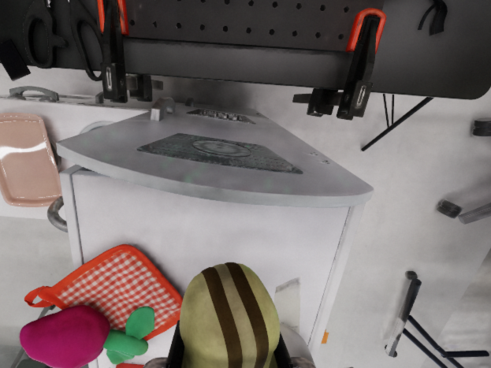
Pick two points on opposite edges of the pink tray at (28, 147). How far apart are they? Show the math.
Actual span ≈ 22.0 cm
Edges: (6, 112), (34, 207)
Apparent span = √((34 - 6)² + (207 - 112)²) = 99 px
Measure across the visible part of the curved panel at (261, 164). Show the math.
Actual span ≈ 25.6 cm
Edges: (96, 129), (374, 189)
Apparent span = √((374 - 96)² + (189 - 129)²) = 284 px
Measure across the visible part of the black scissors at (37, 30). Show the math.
Actual span ≈ 3.8 cm
Edges: (23, 35), (56, 25)
Apparent span = √((56 - 23)² + (35 - 25)²) = 34 px
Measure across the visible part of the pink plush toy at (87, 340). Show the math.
Actual span ≈ 5.6 cm
Edges: (87, 304), (87, 364)
Apparent span = 364 - 304 = 60 px
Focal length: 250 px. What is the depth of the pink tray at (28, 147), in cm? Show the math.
Depth = focal length · actual span / apparent span = 250 · 22.0 / 99 = 55.6 cm
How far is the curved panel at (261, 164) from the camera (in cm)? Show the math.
Depth = focal length · actual span / apparent span = 250 · 25.6 / 284 = 22.5 cm
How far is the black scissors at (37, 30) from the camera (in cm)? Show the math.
Depth = focal length · actual span / apparent span = 250 · 3.8 / 34 = 27.9 cm
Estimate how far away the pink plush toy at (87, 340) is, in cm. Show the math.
Depth = focal length · actual span / apparent span = 250 · 5.6 / 60 = 23.3 cm
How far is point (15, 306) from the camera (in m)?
1.356
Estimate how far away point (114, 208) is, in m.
0.216
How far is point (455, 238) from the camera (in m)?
1.160
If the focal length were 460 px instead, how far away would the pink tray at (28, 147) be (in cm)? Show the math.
Depth = focal length · actual span / apparent span = 460 · 22.0 / 99 = 102.2 cm
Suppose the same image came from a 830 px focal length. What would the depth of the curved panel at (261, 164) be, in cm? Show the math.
Depth = focal length · actual span / apparent span = 830 · 25.6 / 284 = 74.8 cm
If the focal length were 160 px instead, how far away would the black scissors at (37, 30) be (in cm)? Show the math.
Depth = focal length · actual span / apparent span = 160 · 3.8 / 34 = 17.9 cm
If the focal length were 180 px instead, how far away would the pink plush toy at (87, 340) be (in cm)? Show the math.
Depth = focal length · actual span / apparent span = 180 · 5.6 / 60 = 16.8 cm
